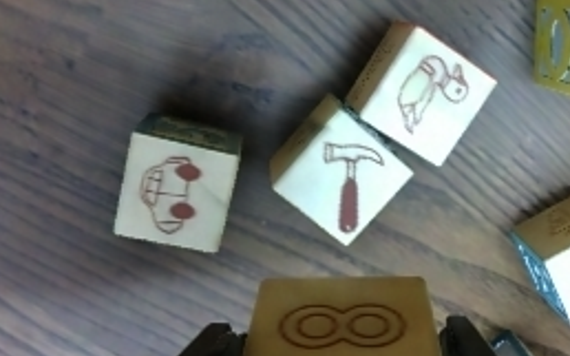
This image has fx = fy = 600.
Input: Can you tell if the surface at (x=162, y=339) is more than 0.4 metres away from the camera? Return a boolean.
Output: false
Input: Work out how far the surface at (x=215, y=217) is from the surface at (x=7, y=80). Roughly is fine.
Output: 0.08 metres
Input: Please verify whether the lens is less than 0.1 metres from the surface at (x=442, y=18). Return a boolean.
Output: false
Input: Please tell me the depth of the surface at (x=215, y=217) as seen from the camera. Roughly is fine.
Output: 0.17 metres
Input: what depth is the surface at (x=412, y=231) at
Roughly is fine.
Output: 0.21 metres
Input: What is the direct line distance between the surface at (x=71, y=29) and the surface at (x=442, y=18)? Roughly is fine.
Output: 0.11 metres
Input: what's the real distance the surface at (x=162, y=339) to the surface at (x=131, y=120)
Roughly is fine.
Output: 0.08 metres
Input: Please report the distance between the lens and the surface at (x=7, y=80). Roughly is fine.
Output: 0.19 metres
